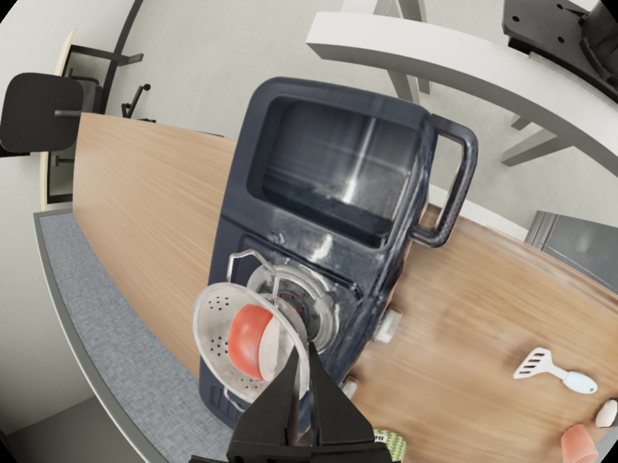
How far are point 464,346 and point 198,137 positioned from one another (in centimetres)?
36.1

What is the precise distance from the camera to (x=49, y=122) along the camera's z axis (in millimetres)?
834

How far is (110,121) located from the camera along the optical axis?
0.423 meters

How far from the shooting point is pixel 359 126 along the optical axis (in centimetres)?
17.9

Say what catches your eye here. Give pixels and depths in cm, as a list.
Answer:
- white slotted spatula (545, 364): 13.8 cm

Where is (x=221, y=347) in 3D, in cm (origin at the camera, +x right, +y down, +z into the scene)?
(-7.0, 9.3, 18.3)

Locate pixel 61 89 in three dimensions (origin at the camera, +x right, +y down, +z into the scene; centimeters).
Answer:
(-145.2, -83.3, 82.5)

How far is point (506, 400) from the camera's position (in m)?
0.158

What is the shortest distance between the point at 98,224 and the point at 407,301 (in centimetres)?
70.6

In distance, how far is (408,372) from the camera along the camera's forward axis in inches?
8.02

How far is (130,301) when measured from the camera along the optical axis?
460 mm

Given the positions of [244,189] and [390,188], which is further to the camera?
[244,189]

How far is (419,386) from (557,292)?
153 millimetres

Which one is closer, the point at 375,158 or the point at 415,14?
the point at 375,158

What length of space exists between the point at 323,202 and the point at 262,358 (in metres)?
0.124

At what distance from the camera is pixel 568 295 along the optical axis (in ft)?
0.424

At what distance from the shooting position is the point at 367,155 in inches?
7.09

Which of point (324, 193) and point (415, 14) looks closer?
point (324, 193)
